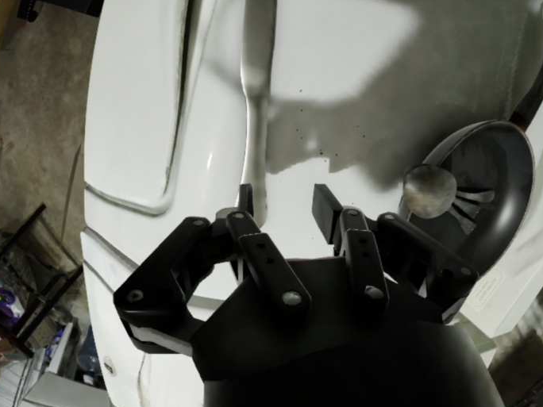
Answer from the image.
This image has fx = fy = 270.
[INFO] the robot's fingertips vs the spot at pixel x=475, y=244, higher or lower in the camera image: higher
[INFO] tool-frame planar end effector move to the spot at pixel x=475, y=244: right: 26.0 cm; down: 9.1 cm
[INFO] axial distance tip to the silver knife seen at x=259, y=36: 3.2 cm
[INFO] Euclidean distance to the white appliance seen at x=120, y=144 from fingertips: 16.0 cm
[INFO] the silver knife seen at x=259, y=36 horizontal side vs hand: left
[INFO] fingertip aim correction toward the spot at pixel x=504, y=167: right: 26.4 cm; up: 1.0 cm
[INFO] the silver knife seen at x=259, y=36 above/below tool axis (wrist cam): up: 9.8 cm
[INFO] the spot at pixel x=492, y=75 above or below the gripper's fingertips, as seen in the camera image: above
